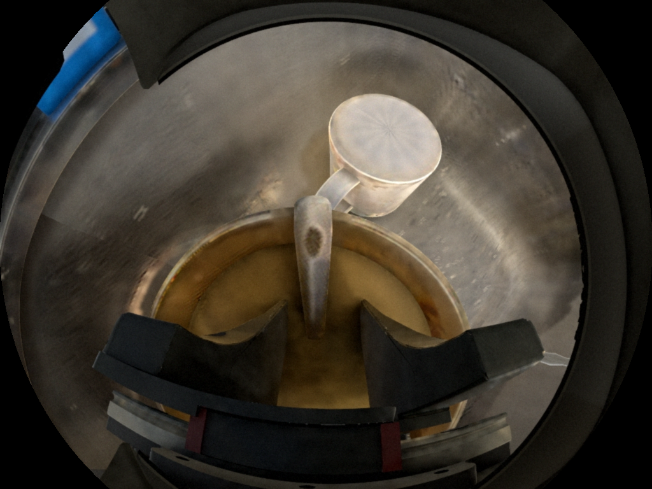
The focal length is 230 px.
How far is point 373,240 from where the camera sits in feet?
0.400

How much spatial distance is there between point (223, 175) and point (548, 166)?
0.292 metres

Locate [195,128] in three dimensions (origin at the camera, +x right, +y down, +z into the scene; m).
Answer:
(-0.087, -0.076, 0.118)

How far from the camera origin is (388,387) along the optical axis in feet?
0.241

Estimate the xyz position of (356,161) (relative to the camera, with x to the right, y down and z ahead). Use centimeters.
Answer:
(1.9, -5.1, 13.1)

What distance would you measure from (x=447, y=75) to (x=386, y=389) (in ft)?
0.762

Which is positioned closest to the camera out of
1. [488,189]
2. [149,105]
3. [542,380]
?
[149,105]

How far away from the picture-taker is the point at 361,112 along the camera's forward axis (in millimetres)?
139

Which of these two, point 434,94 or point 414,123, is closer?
point 414,123

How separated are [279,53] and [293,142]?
0.314 feet

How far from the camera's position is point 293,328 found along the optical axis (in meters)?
0.134

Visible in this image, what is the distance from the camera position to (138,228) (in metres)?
0.128

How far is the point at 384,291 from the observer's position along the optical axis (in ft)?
0.457

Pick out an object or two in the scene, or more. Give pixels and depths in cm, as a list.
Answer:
- white mug (374, 182): 13.5 cm

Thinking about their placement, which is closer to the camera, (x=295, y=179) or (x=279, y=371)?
(x=279, y=371)

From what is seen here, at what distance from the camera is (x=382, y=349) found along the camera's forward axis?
85mm

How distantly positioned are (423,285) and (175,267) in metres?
0.145

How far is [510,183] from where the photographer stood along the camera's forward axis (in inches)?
6.76
